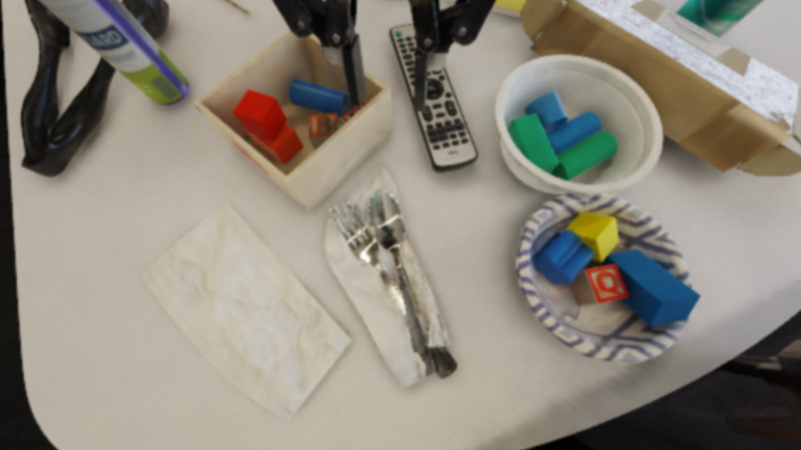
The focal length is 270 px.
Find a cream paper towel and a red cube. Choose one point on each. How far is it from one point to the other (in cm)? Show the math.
Cream paper towel: at (253, 305), depth ≈ 26.1 cm
Red cube: at (256, 122), depth ≈ 25.4 cm
Gap across the image ≈ 17.2 cm
Depth gap = 26.1 - 25.4 = 0.7 cm
Straight-line distance = sqrt(gap across the image^2 + depth gap^2) = sqrt(17.2^2 + 0.7^2) = 17.2 cm
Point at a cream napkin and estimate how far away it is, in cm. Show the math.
Pixel: (399, 347)
Opposite edges: (328, 221), (420, 381)
Span in the image = sqrt((420 - 328)^2 + (381 - 221)^2) = 185 px
Actual span ≈ 17.5 cm
Distance = focal length * actual span / span in the image = 270 * 17.5 / 185 = 25.5 cm
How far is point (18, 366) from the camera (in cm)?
91.8
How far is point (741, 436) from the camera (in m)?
0.876
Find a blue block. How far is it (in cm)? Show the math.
Pixel: (674, 303)
Opposite edges: (631, 308), (661, 267)
Span in the image = sqrt((661 - 631)^2 + (308 - 267)^2) = 51 px
Actual span ≈ 4.3 cm
Distance = focal length * actual span / span in the image = 270 * 4.3 / 51 = 22.8 cm
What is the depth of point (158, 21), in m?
0.347
